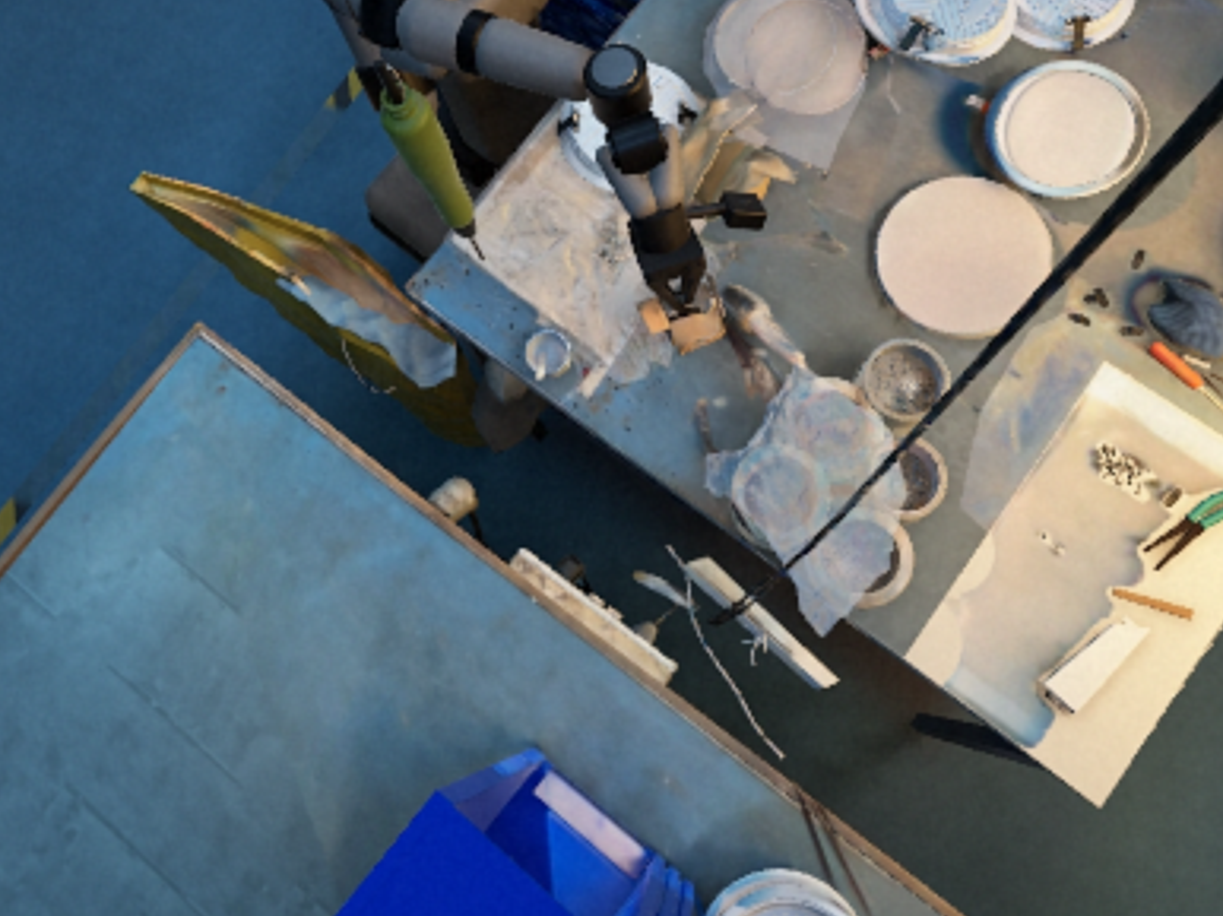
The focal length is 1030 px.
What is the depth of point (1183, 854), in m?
1.809
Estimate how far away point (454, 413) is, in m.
1.750
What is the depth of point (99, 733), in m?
1.200
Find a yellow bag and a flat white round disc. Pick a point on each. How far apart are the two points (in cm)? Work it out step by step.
Yellow bag: pixel (299, 258), depth: about 146.2 cm
Flat white round disc: pixel (980, 270), depth: about 118.8 cm
Difference in the image plane: about 87.1 cm
Depth difference = 146.2 - 118.8 = 27.4 cm
Distance = sqrt(difference in the image plane^2 + depth difference^2) = sqrt(87.1^2 + 27.4^2) = 91.3 cm
